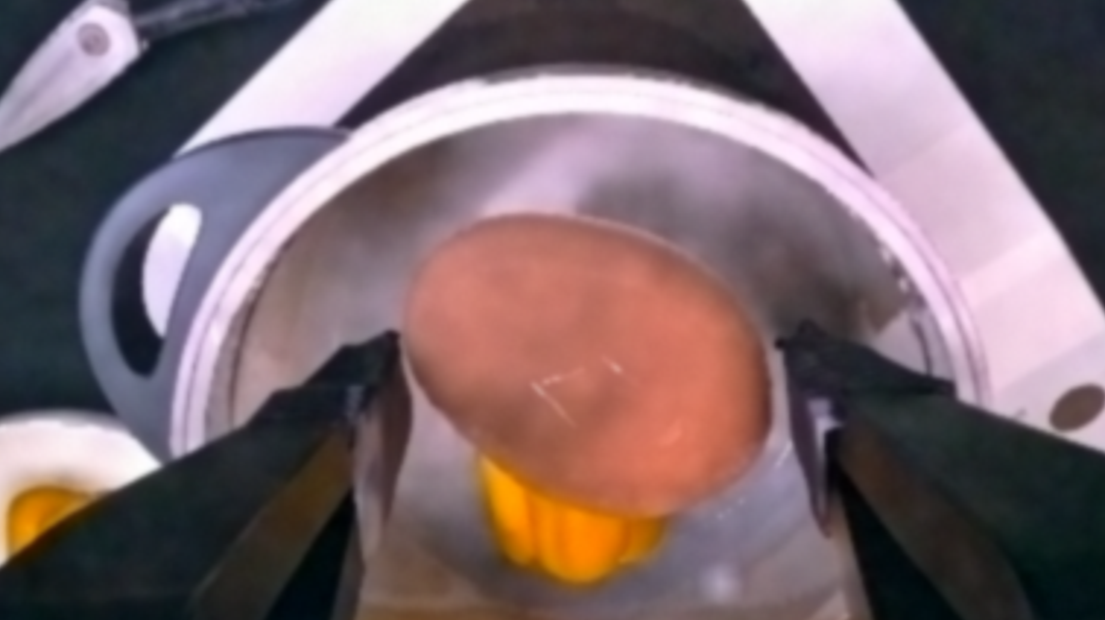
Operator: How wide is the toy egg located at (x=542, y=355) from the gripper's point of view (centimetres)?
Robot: 5.3 centimetres
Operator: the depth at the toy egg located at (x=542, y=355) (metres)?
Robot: 0.130 metres
